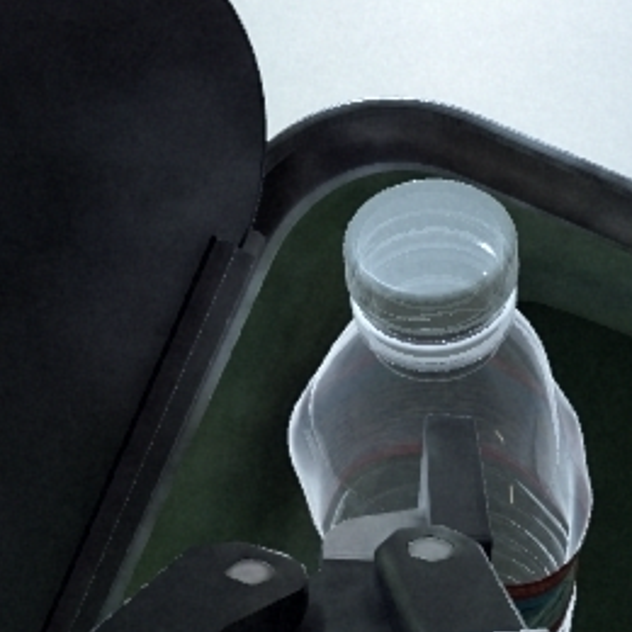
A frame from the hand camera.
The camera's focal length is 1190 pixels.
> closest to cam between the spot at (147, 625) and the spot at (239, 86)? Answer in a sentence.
Looking at the spot at (147, 625) and the spot at (239, 86), the camera sits closer to the spot at (147, 625).
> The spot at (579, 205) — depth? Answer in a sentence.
The distance between the lens and the spot at (579, 205) is 20.4 cm.
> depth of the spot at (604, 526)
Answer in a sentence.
The range from the camera to the spot at (604, 526) is 35.5 cm.
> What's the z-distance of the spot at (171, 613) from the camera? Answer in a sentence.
From the lens, the spot at (171, 613) is about 10.8 cm away.
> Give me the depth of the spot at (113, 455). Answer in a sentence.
The image puts the spot at (113, 455) at a depth of 20.5 cm.
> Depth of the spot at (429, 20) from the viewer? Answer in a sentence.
The camera sees the spot at (429, 20) at a depth of 43.9 cm.
